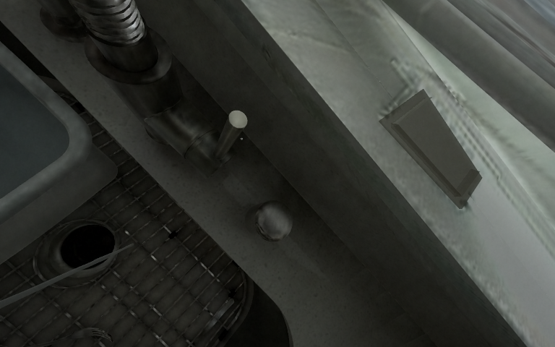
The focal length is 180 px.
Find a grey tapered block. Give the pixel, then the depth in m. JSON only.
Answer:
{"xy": [436, 157], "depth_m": 0.115}

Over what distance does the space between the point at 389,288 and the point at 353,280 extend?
6.0 centimetres

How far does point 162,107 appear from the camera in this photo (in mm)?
149

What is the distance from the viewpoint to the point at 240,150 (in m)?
0.251

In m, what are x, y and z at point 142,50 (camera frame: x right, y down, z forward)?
(-0.081, -0.074, 0.108)

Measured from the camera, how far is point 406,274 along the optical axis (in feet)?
0.697

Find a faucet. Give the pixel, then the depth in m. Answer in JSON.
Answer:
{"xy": [139, 58], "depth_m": 0.110}

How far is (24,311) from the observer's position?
31.7 centimetres

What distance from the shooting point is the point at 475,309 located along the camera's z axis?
123 millimetres

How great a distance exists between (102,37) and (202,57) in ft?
0.402

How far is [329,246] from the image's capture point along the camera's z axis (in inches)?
10.56

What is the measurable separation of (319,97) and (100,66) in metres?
0.136

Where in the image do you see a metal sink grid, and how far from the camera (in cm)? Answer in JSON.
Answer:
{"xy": [231, 294], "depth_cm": 40.0}

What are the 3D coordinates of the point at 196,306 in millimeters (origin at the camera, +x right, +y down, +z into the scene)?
(-180, 296, 396)

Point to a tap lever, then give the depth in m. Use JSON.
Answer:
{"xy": [222, 144], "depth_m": 0.126}

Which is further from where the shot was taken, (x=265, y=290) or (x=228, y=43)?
(x=265, y=290)

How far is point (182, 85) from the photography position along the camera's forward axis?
0.242 meters

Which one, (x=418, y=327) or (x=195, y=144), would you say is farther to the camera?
(x=418, y=327)

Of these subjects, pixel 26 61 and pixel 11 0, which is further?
pixel 26 61

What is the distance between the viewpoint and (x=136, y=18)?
0.095 meters

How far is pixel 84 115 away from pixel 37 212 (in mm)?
243
